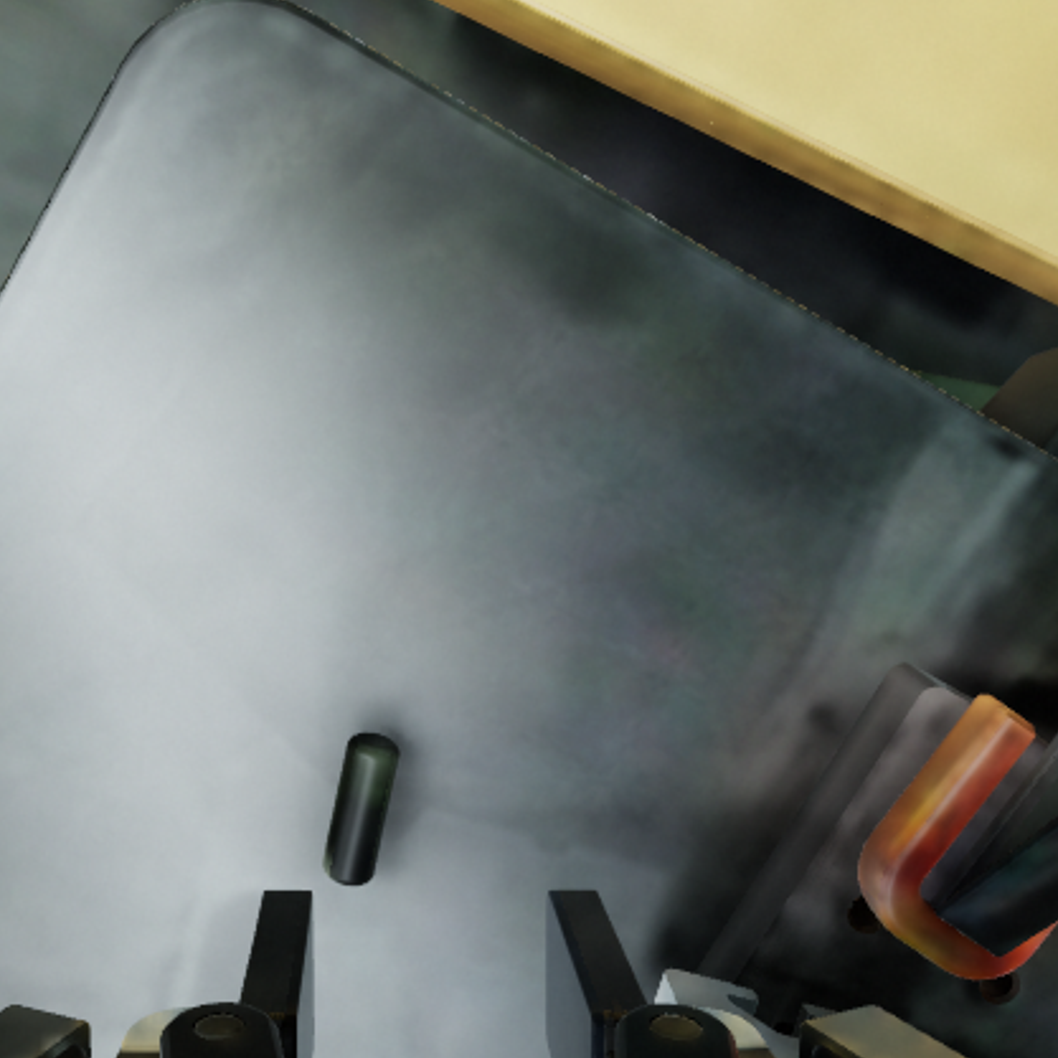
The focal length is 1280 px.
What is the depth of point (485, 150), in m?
0.202
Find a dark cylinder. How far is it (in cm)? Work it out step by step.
Pixel: (351, 797)
Edge pixels: (344, 884), (376, 733)
Size in the image = sqrt((376 - 344)^2 + (884 - 733)^2) = 154 px
Physical size: about 2.5 cm
Distance = focal length * physical size / size in the image = 1280 * 2.5 / 154 = 20.8 cm
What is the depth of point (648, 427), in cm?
20.9
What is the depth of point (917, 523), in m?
0.211
